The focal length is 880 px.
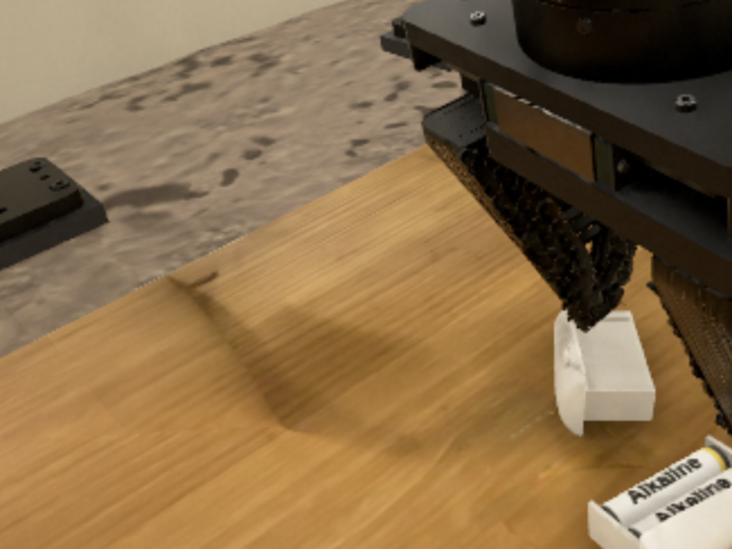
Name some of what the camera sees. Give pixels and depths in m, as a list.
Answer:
- white battery pack [701, 529]: 0.236 m

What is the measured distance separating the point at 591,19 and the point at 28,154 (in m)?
1.091

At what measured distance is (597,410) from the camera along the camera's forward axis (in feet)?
0.963

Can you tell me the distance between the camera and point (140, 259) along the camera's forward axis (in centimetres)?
86.0

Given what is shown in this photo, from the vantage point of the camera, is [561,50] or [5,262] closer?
[561,50]

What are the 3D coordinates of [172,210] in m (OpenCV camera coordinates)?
(-0.201, -0.068, 0.937)

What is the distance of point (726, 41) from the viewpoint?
14.3cm

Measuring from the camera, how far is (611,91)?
5.94 inches

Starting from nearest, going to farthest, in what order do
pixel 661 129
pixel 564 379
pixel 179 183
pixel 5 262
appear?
pixel 661 129 → pixel 564 379 → pixel 5 262 → pixel 179 183

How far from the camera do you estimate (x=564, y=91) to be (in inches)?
6.09

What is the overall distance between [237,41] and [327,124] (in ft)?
1.333

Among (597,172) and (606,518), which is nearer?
(597,172)

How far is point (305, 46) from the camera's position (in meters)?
1.309

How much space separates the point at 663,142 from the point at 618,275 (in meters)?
0.114

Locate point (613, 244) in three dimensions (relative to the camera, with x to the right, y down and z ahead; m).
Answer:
(0.069, -0.009, 0.239)

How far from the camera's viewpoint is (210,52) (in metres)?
1.351

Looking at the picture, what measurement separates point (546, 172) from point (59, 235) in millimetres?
372

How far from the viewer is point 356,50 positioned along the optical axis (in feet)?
4.127
